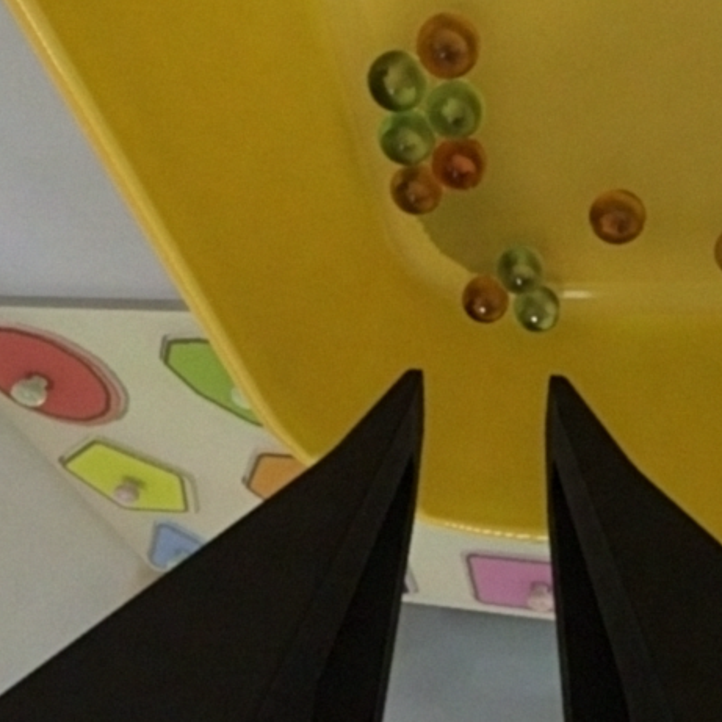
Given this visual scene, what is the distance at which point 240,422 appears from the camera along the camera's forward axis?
24.6cm

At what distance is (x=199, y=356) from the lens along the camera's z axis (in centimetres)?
21.8

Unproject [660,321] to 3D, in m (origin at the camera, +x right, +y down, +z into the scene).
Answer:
(0.080, -0.012, 0.149)

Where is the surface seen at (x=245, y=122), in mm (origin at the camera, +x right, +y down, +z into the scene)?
(-20, -43, 102)

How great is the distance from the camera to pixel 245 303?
113 millimetres

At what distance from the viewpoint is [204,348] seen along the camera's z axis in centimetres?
21.4

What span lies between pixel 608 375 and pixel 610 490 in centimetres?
8.5

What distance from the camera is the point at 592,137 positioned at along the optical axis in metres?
0.119

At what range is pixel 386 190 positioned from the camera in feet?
0.477

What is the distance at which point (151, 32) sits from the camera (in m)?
0.082

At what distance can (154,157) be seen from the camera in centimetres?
8.9

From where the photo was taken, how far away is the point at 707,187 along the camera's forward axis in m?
0.121

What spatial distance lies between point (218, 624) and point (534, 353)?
118 mm

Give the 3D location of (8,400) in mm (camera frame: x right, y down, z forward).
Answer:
(-139, 7, 282)
